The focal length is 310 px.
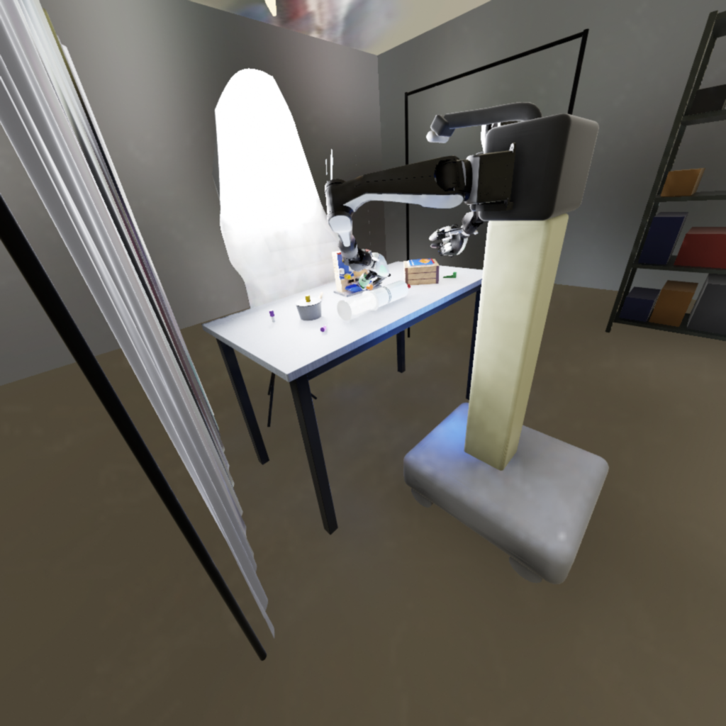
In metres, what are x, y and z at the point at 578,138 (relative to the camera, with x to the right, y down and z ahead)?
(0.453, -0.471, 0.641)

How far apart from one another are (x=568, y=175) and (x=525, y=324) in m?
0.348

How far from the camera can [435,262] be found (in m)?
1.400

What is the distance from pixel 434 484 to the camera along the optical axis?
44.05 inches

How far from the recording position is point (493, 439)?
1.072 m

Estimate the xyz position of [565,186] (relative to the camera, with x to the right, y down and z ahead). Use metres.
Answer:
(0.442, -0.387, 0.668)

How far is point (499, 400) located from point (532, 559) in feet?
1.582

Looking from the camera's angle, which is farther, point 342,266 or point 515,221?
point 342,266

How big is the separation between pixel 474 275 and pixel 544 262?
0.729 metres

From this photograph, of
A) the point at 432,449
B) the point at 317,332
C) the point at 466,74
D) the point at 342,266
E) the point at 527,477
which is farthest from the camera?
the point at 466,74

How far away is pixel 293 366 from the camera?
81.3 centimetres

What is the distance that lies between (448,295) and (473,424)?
1.686 ft

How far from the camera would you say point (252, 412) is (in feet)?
4.551

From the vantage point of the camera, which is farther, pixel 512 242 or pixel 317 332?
pixel 317 332

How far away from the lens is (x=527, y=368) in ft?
3.060

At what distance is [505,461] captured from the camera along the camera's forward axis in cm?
109.0

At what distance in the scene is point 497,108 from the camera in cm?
73.6
